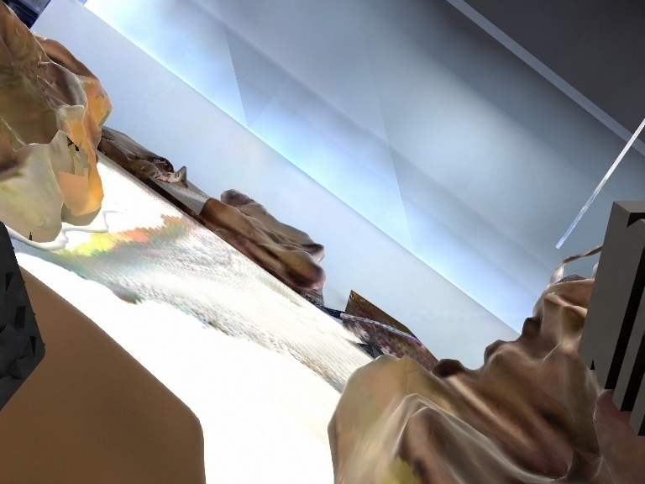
Which is the more distant of the surface at (112,383) and the surface at (446,481)?
[a] the surface at (112,383)
[b] the surface at (446,481)
=> b
how far away is the surface at (30,313) from the camera in this shot
[a] 2.8 inches
[b] 1.5 inches
=> a
Guess how far the surface at (217,207) is from the lens.
[a] 162.5 inches
[b] 79.4 inches
[c] 113.6 inches
[d] 55.5 inches
=> d
What depth would a depth sensor at the camera report for the surface at (118,466)?
[a] 12.1 inches
[b] 5.5 inches
[c] 8.1 inches
=> c
Tell me the distance from the viewpoint to the surface at (596,424).
[a] 23.9 inches
[b] 11.3 inches
[c] 50.6 inches
=> b
If you measured straight from the surface at (446,481) to the surface at (30,313) with a ruler, what would you get?
[a] 18.4 inches
[b] 11.0 inches
=> b
Estimate how far from the lens the surface at (75,449) is.
[a] 2.8 inches
[b] 4.7 inches
[c] 7.7 inches
[d] 12.7 inches
=> c
